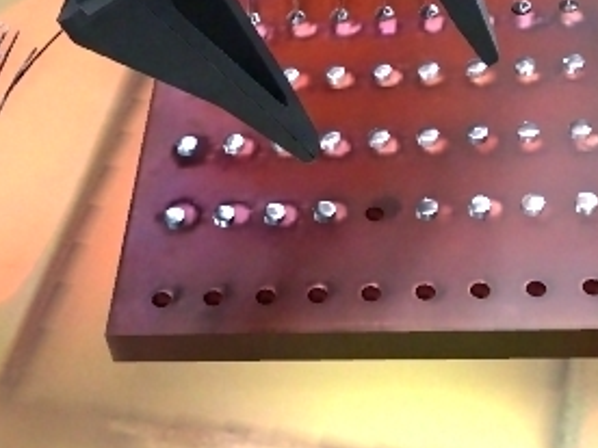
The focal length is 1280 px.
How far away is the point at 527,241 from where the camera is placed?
0.368m

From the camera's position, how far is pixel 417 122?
15.86 inches

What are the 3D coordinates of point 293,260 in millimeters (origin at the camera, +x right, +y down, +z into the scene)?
(-2, 11, 371)

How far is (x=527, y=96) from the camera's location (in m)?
0.406

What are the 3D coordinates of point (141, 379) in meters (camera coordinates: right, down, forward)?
(-0.049, 0.049, 0.395)

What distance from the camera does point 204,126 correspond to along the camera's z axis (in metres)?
0.410

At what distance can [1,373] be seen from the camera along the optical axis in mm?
400

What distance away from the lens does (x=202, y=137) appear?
40.7 cm

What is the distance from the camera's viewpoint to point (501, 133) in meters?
0.397

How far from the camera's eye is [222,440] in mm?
378

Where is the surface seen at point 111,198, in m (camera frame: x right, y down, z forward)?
(-0.066, -0.009, 0.447)

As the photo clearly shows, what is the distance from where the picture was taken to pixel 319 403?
384mm
